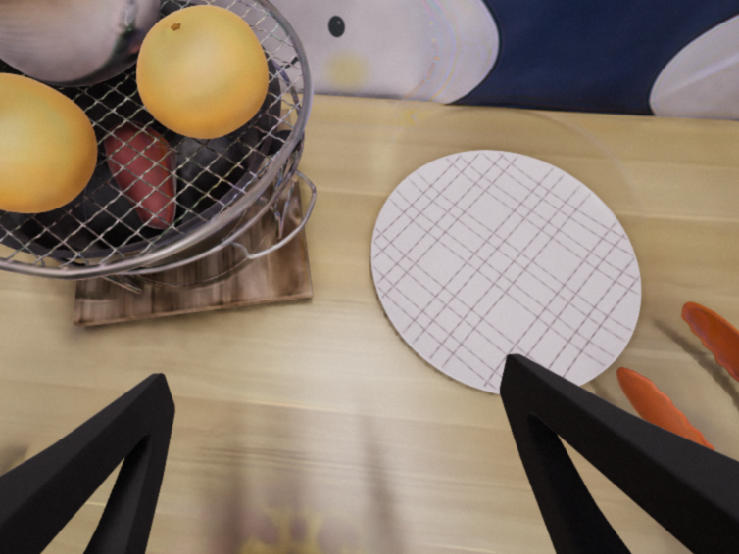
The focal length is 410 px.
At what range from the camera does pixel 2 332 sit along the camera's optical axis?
1.150 feet

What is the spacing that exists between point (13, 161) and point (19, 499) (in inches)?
7.33

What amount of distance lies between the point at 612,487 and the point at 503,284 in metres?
0.183

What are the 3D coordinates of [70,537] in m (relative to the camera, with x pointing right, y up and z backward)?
(-0.238, -0.207, -0.303)

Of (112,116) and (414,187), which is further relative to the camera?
(414,187)

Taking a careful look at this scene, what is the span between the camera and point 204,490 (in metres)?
0.325

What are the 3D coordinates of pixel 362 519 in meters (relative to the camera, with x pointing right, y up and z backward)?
(-0.008, -0.192, -0.332)

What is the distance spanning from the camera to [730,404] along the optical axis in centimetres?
39.5

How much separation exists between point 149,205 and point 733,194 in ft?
1.887

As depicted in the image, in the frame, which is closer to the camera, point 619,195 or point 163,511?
point 163,511

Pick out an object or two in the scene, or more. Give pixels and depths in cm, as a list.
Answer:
- small black grill stove [216,240]: 32.6 cm
- round wire grill [155,253]: 20.1 cm
- white plate [457,234]: 42.7 cm

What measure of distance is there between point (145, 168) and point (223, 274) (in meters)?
0.113

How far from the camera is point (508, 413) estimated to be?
113mm

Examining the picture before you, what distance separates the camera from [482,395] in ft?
1.233

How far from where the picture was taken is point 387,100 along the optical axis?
488 mm

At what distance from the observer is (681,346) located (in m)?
0.410

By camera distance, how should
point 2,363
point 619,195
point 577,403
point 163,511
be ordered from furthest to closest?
point 619,195, point 2,363, point 163,511, point 577,403

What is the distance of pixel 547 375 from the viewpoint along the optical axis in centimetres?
9.7
